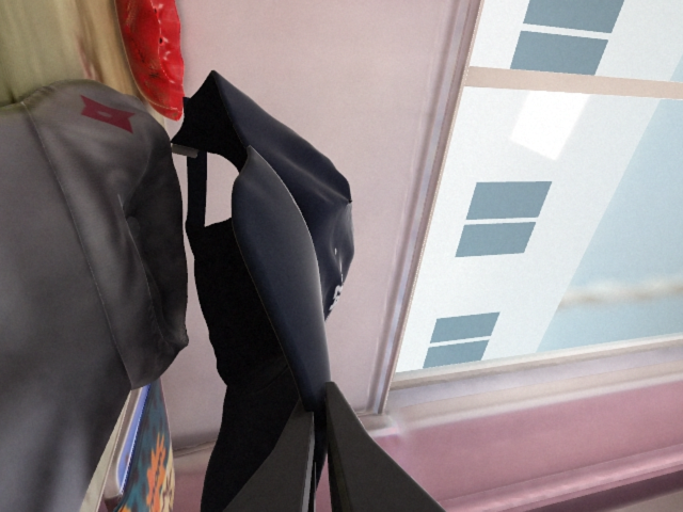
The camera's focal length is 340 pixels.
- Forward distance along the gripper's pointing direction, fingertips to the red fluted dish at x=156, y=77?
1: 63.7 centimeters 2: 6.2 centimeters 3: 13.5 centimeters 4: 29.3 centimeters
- 4: 29.3 centimeters
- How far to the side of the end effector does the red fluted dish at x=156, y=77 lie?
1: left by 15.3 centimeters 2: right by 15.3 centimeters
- 1: left by 15.3 centimeters
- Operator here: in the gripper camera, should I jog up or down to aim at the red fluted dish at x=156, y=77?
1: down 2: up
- 2: up
